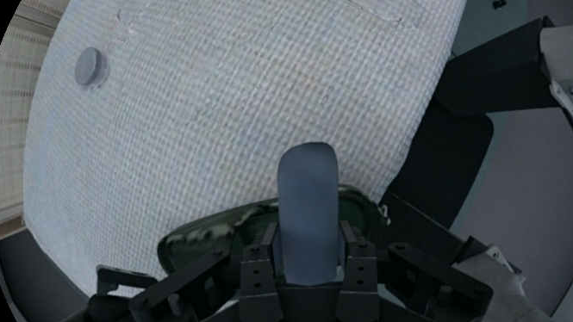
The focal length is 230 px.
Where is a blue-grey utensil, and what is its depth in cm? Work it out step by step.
Location: (314, 209)
Edge pixels: (279, 213), (338, 213)
Size in the image = 338 − 279 = 59 px
True size ≈ 3.8 cm
Depth = focal length × true size ÷ size in the image = 230 × 3.8 ÷ 59 = 14.8 cm
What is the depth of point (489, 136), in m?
0.857
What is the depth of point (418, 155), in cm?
85.3
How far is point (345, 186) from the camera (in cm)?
25.4
